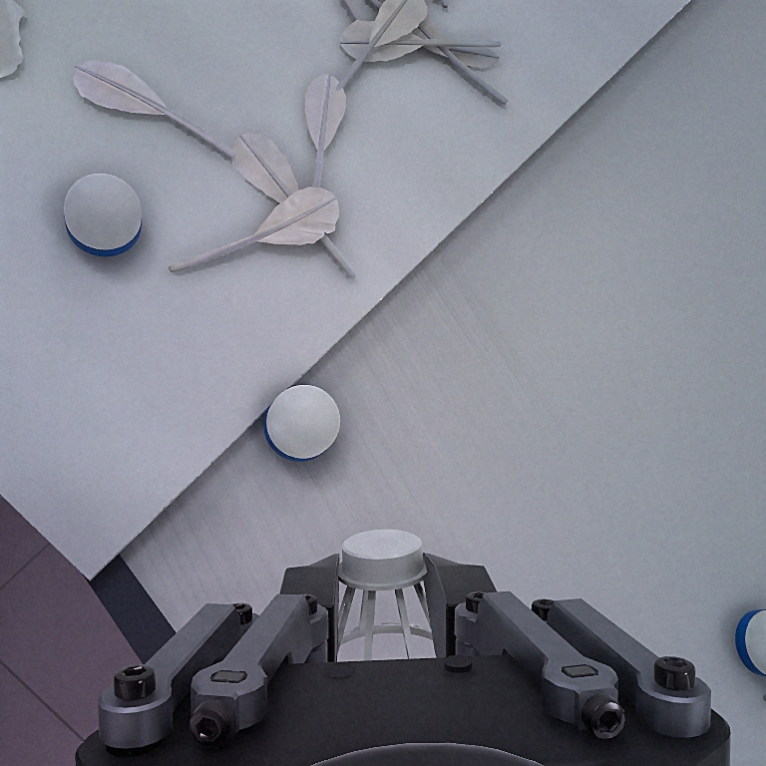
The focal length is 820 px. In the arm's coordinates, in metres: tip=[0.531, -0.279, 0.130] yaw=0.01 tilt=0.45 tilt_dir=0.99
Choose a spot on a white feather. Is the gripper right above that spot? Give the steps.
White feather: at (290, 225)
Spot straight below the gripper: (325, 574)
Gap right in the image: about -0.017 m
Gap up in the image: about 0.132 m
Image right, in the arm's axes = (cos(yaw), sin(yaw)) = (cos(0.01), sin(0.01)) = (1.000, 0.010)
Image up, in the arm's axes = (-sin(yaw), cos(yaw)) = (-0.010, 1.000)
Move = gap right * image right + gap up * image up = -0.017 * (1.000, 0.010) + 0.132 * (-0.010, 1.000) = (-0.018, 0.132) m
Target = tip + move = (0.531, -0.279) + (-0.018, 0.132) = (0.513, -0.147) m
Distance to move = sqrt((-0.018)^2 + 0.132^2) = 0.133 m
Lined up (within 0.02 m)? 0.133 >= 0.02, so no
